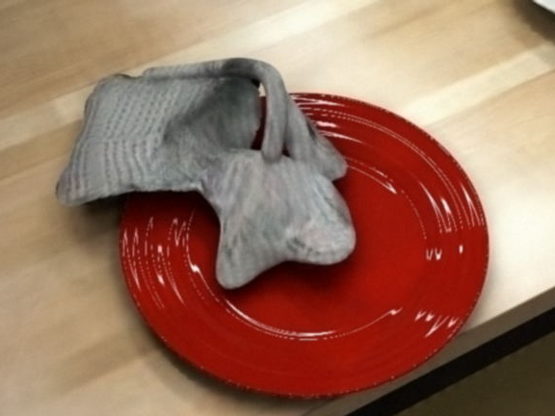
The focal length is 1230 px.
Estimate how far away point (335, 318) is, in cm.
86.9
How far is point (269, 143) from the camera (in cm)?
87.5
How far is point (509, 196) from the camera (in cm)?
93.8
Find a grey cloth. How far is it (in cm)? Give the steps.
Position in the image: (188, 119)
Edges: (89, 94), (355, 232)
Size in the image = sqrt((355 - 89)^2 + (232 - 94)^2) = 300 px
True size: about 23.0 cm
Depth = focal length * true size / size in the image = 1230 * 23.0 / 300 = 94.3 cm
